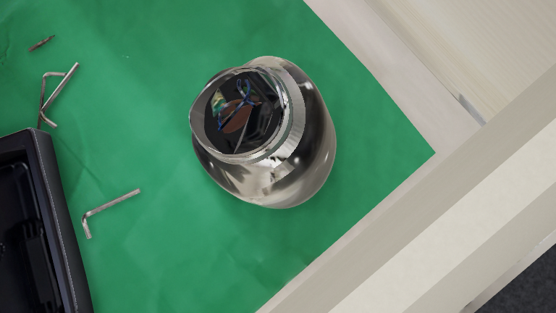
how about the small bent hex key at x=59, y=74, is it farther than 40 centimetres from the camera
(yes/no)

Yes

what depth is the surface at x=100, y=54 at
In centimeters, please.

91.1 centimetres

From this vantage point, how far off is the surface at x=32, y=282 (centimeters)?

87.7 centimetres

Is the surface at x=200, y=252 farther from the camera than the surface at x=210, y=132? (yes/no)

Yes

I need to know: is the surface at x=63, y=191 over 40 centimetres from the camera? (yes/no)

Yes

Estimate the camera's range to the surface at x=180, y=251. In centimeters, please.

86.4 centimetres

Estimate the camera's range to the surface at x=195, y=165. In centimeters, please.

87.6 centimetres

